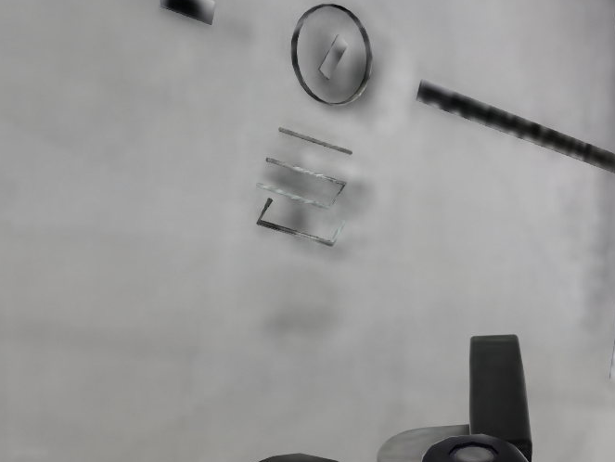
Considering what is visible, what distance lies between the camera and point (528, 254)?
0.25 metres

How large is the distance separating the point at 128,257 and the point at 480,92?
90 mm

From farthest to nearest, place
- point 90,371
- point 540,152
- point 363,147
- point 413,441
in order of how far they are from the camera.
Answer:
point 540,152 > point 363,147 > point 90,371 > point 413,441

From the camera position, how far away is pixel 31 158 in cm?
17.7

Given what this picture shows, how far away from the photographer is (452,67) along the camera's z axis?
0.758 ft

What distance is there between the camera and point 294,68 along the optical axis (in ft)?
0.67

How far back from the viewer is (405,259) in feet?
0.74

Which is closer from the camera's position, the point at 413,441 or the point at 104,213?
the point at 413,441

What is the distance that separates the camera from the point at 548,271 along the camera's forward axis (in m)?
0.25

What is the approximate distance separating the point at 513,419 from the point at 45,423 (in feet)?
0.27

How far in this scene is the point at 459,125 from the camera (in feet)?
0.77

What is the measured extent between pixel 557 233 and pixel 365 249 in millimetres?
58

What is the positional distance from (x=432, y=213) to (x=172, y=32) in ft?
0.22

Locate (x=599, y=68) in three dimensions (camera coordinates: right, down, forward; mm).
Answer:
(70, -39, 260)

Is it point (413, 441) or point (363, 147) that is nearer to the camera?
point (413, 441)

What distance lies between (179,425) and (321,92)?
0.07 metres

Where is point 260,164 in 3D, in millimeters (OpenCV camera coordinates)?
(-8, -12, 203)

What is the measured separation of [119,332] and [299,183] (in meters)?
0.04

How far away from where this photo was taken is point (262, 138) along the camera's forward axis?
203mm

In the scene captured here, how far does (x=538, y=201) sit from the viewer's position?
0.816 ft

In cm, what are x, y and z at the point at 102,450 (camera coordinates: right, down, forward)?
(-3.4, 3.7, 18.6)

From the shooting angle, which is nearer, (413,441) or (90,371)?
(413,441)

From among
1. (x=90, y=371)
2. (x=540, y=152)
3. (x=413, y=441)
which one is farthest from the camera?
(x=540, y=152)
